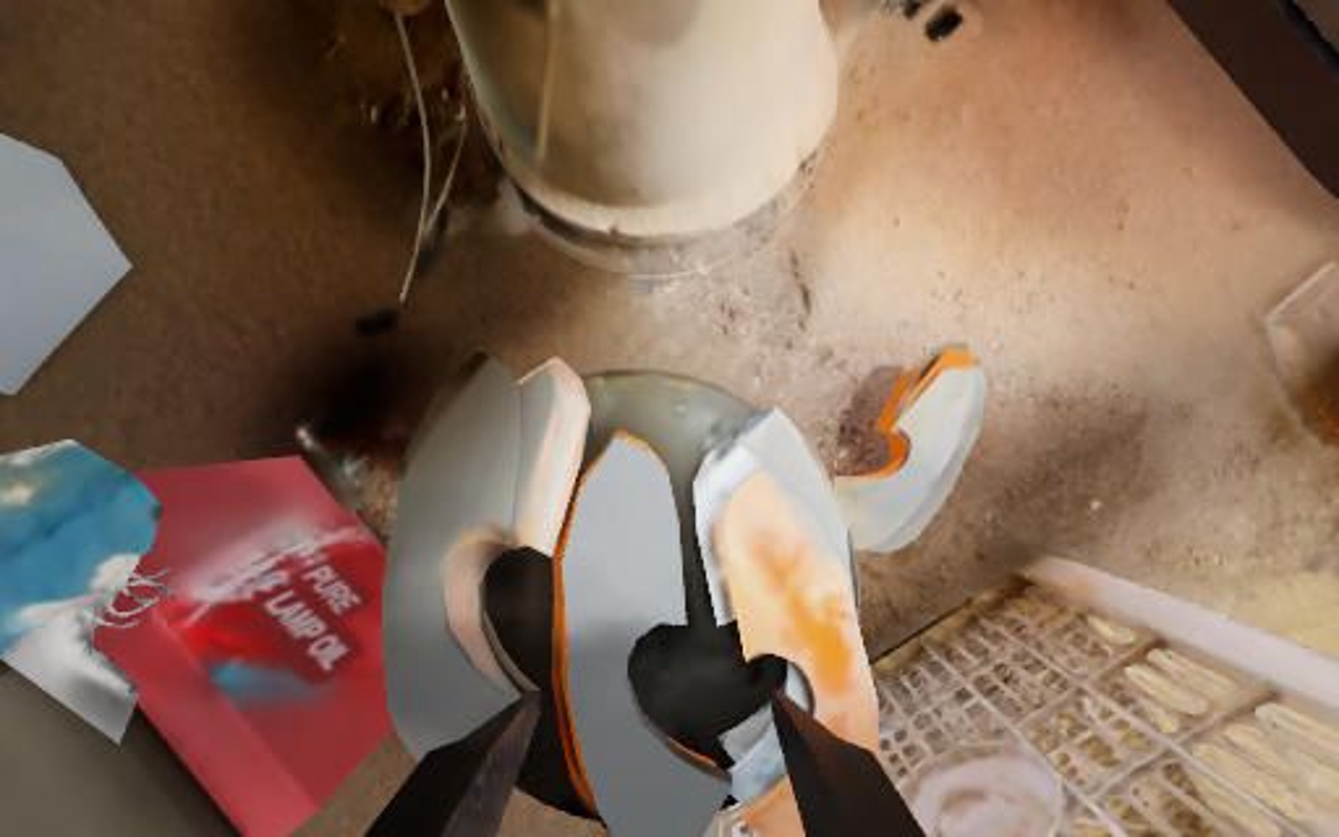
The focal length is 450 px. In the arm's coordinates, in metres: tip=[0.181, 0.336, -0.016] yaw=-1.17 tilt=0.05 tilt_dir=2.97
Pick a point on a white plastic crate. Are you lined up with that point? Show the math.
White plastic crate: at (1023, 780)
Spot straight below the gripper: (663, 613)
Offset right in the image ≈ 0.201 m
Offset up in the image ≈ -0.131 m
Image right, in the arm's axes = (cos(yaw), sin(yaw)) = (cos(-1.17), sin(-1.17)) = (0.390, -0.921)
Image up, in the arm's axes = (-sin(yaw), cos(yaw)) = (0.921, 0.390)
Move = offset right * image right + offset up * image up = 0.201 * (0.390, -0.921) + (-0.131) * (0.921, 0.390) = (-0.042, -0.236) m
Goal = tip + move = (0.181, 0.336) + (-0.042, -0.236) = (0.139, 0.100) m
Length of the move = sqrt((-0.042)^2 + (-0.236)^2) = 0.240 m
Lined up (within 0.02 m)? 0.240 >= 0.02, so no
